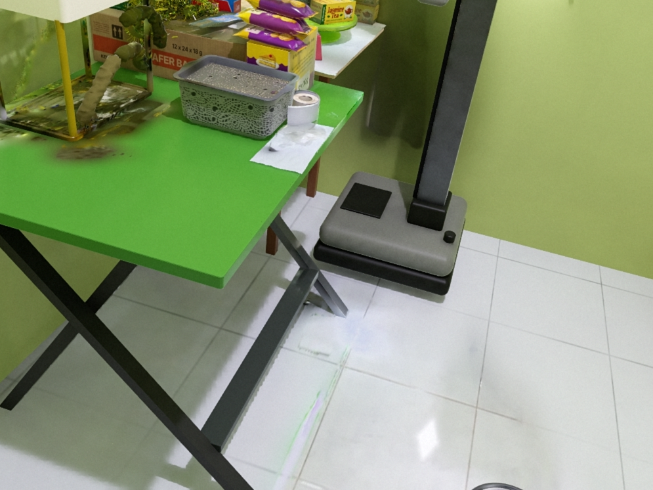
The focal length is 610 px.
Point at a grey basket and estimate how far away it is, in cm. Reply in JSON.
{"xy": [188, 71], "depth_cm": 137.7}
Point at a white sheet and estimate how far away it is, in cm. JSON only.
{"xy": [287, 142], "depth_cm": 137.0}
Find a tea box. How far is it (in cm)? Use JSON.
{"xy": [336, 8], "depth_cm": 183.5}
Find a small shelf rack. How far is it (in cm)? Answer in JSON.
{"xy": [54, 106], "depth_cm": 135.7}
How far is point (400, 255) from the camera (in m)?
2.044
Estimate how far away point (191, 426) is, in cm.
134.3
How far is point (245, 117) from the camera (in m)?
1.332
